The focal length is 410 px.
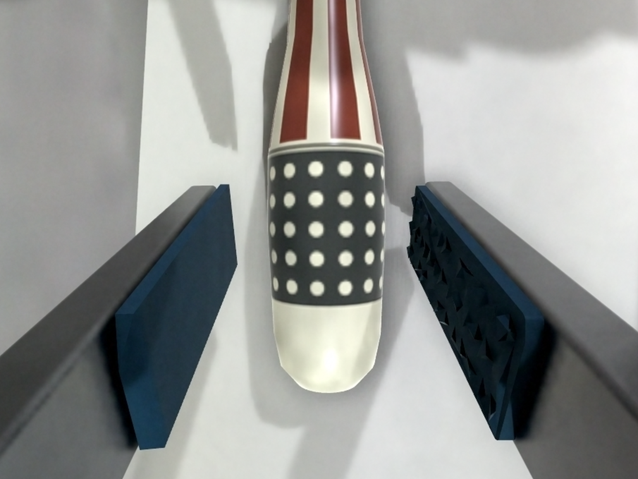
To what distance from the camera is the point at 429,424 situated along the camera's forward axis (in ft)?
0.360

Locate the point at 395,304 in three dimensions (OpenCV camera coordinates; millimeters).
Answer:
(21, 18, 112)

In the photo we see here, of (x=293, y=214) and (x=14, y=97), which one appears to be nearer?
(x=293, y=214)

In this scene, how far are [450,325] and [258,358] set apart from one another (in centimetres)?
7.9

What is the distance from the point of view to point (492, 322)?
5.0 cm

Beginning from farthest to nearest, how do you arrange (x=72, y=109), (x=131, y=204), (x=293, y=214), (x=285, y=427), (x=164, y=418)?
(x=131, y=204) > (x=72, y=109) > (x=285, y=427) > (x=293, y=214) > (x=164, y=418)

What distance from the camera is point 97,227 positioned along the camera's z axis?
164 mm

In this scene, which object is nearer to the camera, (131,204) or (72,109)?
(72,109)

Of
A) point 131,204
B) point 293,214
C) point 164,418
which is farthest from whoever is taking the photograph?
point 131,204

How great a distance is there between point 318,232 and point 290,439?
0.075 metres

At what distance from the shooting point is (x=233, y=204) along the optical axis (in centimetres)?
13.2

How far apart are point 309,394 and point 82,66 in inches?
5.62

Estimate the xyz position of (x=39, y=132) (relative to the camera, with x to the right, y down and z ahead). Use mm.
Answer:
(-97, -37, 139)

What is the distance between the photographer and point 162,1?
0.139 meters

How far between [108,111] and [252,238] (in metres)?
0.088

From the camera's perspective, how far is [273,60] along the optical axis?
12.4 centimetres

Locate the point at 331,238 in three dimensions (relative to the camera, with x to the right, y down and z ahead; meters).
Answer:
(0.003, 0.000, 0.090)

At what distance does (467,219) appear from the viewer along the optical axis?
0.069 meters

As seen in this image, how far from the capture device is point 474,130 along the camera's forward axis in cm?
10.3

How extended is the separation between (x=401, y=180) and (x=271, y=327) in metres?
0.060

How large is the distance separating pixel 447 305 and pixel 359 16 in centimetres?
7.2

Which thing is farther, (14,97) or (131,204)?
(131,204)

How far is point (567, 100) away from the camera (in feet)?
0.311
